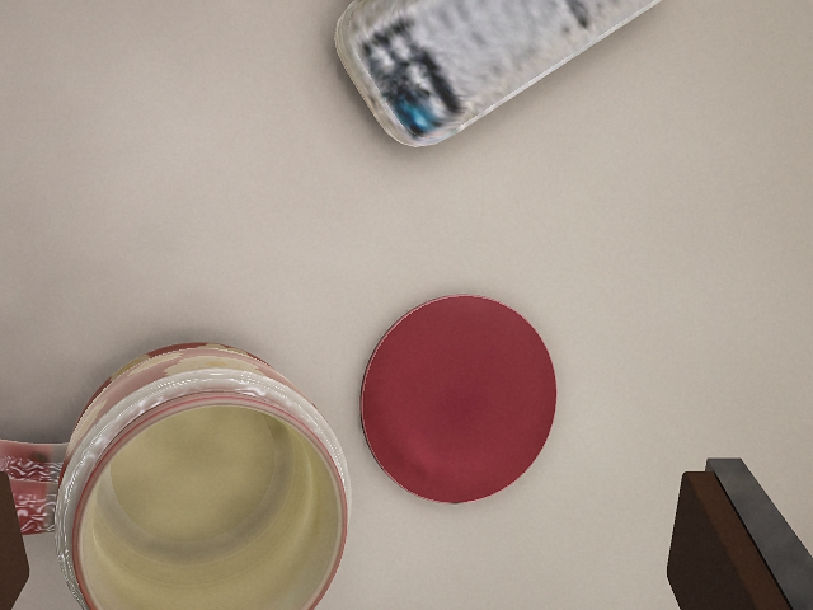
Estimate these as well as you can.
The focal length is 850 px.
[request] From the tips of the fingers, how far forward along the approach axis is the red round coaster at x=465, y=423? (in millimetres)
[reply] approximately 236 millimetres
[request] what's the forward distance to pixel x=318, y=442 from the fingertips along the gripper's axis
(in millimetres)
[reply] approximately 138 millimetres
[request] Along the tool's pointing axis, how far past the tip is pixel x=413, y=422? (in millimetres)
[reply] approximately 230 millimetres
[request] The red round coaster at x=465, y=423 left of the gripper?
[reply] nope
[request] Distance from the jaw tips to pixel x=64, y=520 along the approach axis? (in millimetres)
[reply] approximately 125 millimetres
[request] Is pixel x=318, y=442 positioned to the left or right of the gripper in this frame?
[reply] left
[request] Relative to my gripper, is pixel x=64, y=520 on the left or the right?
[reply] left
